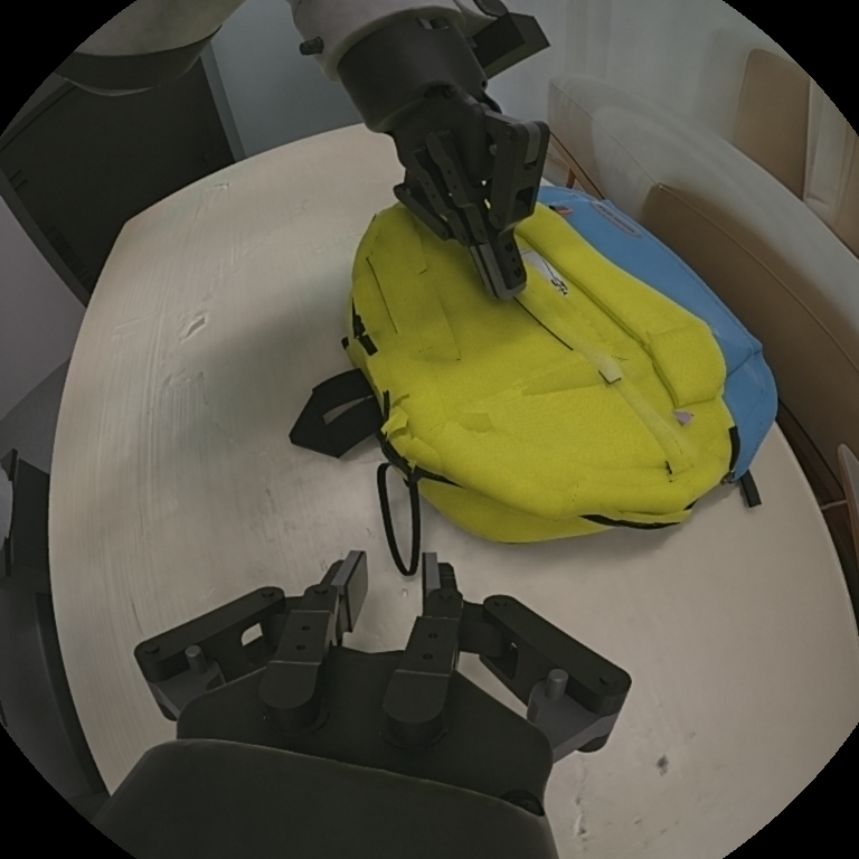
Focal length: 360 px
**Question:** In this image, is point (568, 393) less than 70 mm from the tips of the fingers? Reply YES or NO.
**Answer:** NO

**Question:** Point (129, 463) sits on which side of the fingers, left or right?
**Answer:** Left, no doubt.

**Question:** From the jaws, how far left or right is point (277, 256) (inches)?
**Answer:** Should be 5.8 in to the left.

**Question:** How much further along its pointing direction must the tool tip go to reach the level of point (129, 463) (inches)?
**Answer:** Around 3.2 in forward.

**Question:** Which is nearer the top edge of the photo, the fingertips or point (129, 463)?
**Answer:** Point (129, 463) is closer to the top edge than the fingertips.

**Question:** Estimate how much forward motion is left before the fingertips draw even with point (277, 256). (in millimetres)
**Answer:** Still 199 mm.

